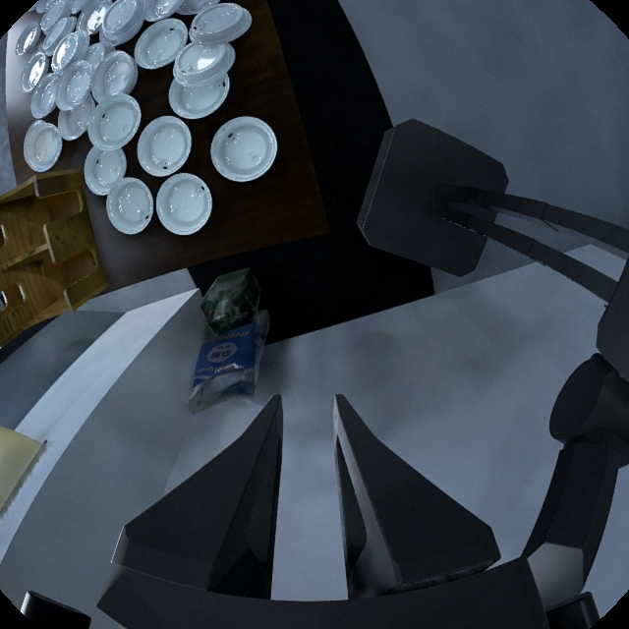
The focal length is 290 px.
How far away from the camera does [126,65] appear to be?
0.821ft

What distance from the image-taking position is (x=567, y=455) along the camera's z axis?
8.20 inches

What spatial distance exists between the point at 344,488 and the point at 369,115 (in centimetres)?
149.5

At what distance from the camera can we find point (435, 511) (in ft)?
0.132

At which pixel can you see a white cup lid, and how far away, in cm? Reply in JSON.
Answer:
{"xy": [201, 57], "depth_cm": 25.3}

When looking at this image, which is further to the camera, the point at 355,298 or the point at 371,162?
the point at 355,298

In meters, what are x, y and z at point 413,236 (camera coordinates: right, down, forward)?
(0.438, -0.347, 1.196)

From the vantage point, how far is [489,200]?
70.8 centimetres

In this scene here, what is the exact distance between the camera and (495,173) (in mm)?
1033

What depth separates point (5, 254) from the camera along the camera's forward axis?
0.267m

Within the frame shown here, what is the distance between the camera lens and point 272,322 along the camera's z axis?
1674mm

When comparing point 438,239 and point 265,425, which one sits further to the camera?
point 438,239

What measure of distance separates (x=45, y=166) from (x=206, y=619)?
0.634 meters

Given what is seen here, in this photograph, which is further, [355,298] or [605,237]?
[355,298]

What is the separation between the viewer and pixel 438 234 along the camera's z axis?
118.5 cm

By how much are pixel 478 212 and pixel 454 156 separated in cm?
28.2

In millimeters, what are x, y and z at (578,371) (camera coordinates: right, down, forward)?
(375, 82, 282)

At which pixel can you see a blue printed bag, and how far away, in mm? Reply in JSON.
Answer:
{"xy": [234, 359], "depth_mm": 1206}

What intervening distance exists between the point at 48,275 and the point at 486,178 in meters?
1.545
